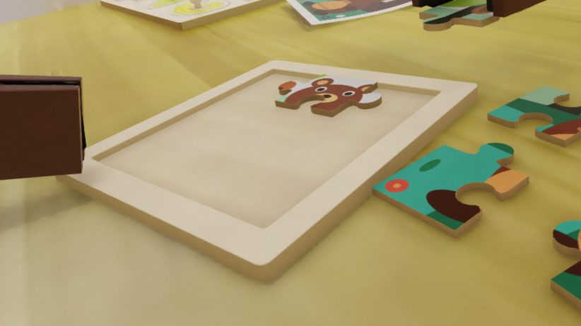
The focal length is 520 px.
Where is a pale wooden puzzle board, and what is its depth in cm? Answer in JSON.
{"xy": [257, 154], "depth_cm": 16.9}
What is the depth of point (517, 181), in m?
0.133
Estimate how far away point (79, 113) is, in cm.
15.3
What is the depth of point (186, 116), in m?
0.208
